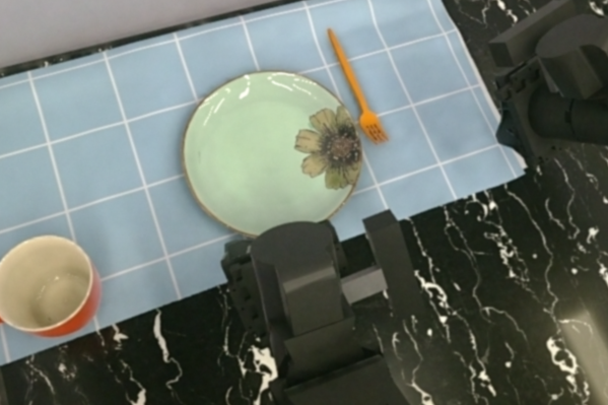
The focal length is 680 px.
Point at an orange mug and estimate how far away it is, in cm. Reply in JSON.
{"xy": [52, 291], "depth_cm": 67.7}
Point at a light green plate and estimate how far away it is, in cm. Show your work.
Pixel: (309, 165)
Endpoints: (183, 172), (357, 128)
Size in pixels = √((357 - 183)² + (172 - 128)²) = 179 px
Actual size ≈ 19.9 cm
Depth = focal length × actual size / size in pixels = 680 × 19.9 / 179 = 75.6 cm
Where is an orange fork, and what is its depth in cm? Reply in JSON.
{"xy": [372, 119], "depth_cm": 82.0}
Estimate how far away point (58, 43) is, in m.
0.80
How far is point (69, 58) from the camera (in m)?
0.80
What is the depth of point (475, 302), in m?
0.75
